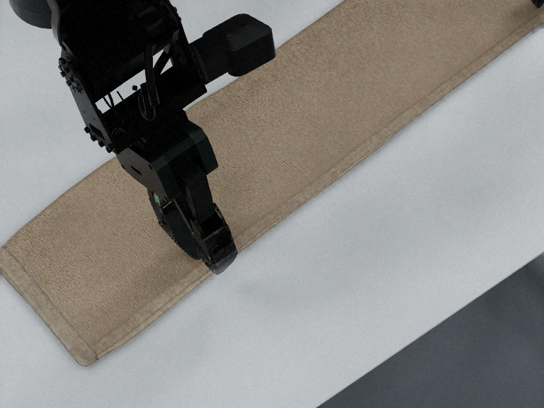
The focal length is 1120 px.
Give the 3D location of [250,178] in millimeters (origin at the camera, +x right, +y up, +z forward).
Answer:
(-22, 25, 1125)

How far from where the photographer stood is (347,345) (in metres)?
1.043

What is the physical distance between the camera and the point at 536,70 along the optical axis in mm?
1206

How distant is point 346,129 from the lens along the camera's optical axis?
115.6cm

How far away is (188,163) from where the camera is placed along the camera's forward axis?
0.947m

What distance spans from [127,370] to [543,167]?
1.537 feet

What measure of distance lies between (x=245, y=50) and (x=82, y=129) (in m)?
0.281

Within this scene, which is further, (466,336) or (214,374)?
(466,336)

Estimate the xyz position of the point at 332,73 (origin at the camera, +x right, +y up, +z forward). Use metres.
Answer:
(0.065, 0.139, 1.192)

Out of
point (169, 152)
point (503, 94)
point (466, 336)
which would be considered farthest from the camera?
point (466, 336)

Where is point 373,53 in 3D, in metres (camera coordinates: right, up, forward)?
(0.110, 0.163, 1.207)

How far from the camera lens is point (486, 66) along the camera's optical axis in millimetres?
1207

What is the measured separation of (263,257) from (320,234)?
2.43 inches

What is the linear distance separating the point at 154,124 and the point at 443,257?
1.108ft

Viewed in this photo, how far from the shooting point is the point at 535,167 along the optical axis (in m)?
1.145

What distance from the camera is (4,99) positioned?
3.849ft

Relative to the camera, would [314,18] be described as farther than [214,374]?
Yes

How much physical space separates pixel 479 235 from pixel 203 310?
283 millimetres

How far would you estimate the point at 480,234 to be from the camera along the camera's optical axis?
1105mm

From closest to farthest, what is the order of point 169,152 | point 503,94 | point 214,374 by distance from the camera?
point 169,152, point 214,374, point 503,94

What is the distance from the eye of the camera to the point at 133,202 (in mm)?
1108

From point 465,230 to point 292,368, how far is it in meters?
0.227

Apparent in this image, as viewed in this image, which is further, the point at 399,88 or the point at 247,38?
the point at 399,88
